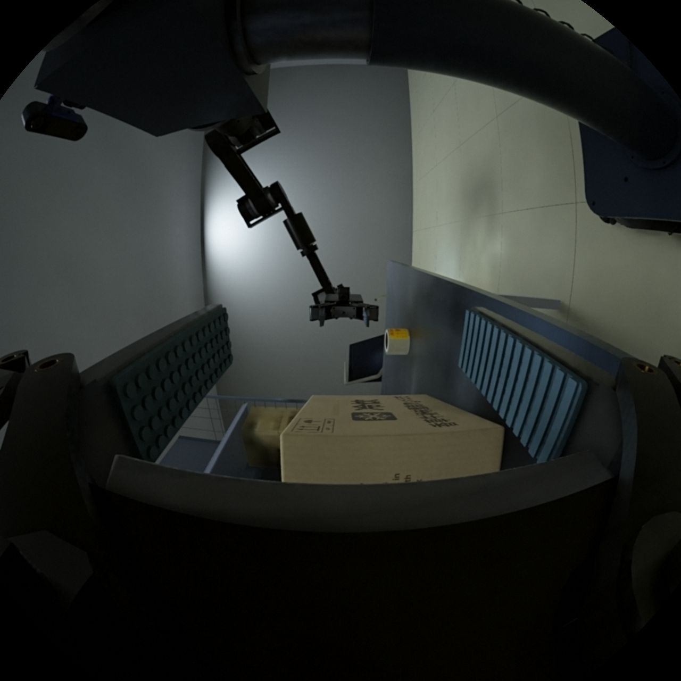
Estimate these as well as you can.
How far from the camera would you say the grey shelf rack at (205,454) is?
130 centimetres
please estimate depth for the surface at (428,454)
24 centimetres
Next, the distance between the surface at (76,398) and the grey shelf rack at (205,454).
155 centimetres
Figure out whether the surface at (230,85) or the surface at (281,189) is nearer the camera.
the surface at (230,85)
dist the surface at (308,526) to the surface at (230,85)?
46 centimetres
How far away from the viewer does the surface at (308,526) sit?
2 centimetres
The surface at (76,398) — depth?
3 centimetres
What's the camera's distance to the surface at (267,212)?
79 centimetres
